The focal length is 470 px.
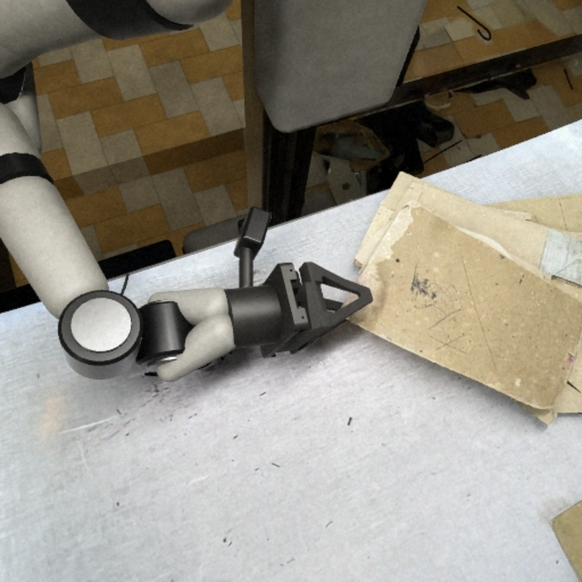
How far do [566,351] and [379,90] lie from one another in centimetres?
37.7

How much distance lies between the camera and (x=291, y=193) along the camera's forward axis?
102.5 centimetres

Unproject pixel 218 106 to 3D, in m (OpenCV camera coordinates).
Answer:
(-0.246, -0.630, 1.616)

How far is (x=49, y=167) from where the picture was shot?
4.909ft

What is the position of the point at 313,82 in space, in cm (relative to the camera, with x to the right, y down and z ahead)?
(2.5, -23.1, 52.4)

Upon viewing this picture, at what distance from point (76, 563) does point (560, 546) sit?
0.49 m

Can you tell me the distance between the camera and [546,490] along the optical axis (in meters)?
0.51

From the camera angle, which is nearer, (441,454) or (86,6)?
(86,6)

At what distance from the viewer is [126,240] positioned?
155.7cm

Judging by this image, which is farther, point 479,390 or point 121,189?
point 121,189

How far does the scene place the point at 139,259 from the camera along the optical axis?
106.6cm

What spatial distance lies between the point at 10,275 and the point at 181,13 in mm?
1423

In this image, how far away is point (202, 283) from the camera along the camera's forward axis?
1.844 ft

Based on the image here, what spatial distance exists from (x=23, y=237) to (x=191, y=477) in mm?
284

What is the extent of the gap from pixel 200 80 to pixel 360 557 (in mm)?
1587

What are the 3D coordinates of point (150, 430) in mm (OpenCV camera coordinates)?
(-149, 148, 503)

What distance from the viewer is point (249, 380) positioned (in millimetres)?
529

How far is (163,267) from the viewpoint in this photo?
565 millimetres

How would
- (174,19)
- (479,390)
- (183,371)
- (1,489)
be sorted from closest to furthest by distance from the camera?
1. (174,19)
2. (183,371)
3. (1,489)
4. (479,390)

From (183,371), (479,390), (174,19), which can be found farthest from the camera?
(479,390)

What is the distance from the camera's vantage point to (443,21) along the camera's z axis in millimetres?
1815

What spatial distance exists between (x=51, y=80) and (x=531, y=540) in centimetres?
182.0

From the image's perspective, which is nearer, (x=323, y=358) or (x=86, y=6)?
(x=86, y=6)
